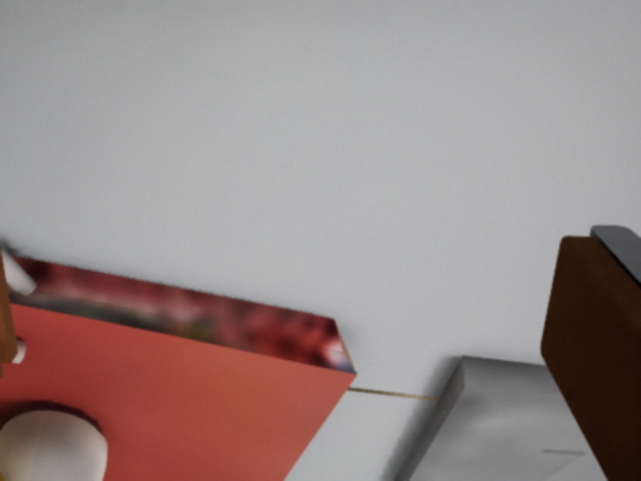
- What is the distance between the camera and the surface at [114, 186]?
- approximately 0.176m
- Where along the depth axis is the surface at [347, 165], counting from the camera?
- approximately 0.167m
- How far into the scene is the surface at [600, 257], counting from the camera?
- approximately 0.066m
